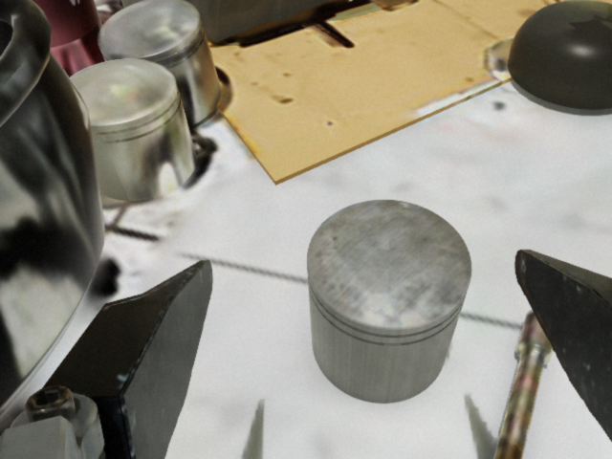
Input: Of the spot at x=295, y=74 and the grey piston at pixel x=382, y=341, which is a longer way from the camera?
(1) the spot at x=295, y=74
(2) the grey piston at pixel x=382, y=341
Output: (1) the spot at x=295, y=74
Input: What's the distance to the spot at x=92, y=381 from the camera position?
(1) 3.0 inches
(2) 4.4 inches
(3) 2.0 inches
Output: (1) 3.0 inches
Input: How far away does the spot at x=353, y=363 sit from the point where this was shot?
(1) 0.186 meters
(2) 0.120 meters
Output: (1) 0.186 meters
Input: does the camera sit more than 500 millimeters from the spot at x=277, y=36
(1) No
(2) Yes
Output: (1) No
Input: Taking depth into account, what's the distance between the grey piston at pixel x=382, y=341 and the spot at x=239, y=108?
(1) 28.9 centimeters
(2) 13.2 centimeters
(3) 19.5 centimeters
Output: (3) 19.5 centimeters
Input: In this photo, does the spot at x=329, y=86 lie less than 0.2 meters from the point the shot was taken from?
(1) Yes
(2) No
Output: (2) No
